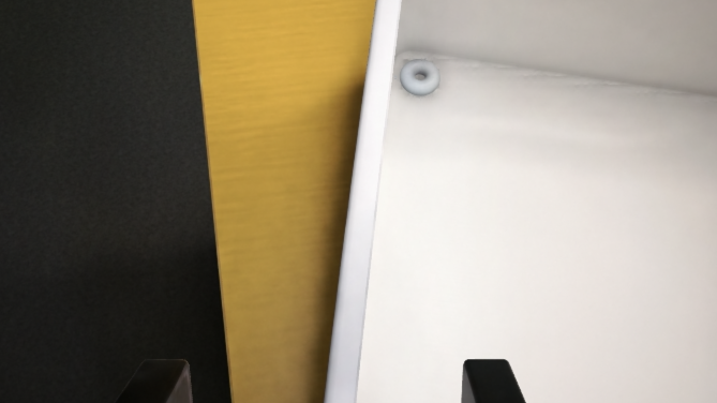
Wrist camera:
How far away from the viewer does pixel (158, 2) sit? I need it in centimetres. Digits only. 124.7
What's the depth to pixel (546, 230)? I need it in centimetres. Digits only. 32.0
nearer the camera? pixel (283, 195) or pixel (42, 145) pixel (283, 195)
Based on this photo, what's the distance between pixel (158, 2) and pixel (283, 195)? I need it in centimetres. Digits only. 104.0
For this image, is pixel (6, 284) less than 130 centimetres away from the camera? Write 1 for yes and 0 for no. 1
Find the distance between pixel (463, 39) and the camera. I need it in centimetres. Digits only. 34.5
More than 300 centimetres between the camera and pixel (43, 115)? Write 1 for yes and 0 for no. 0
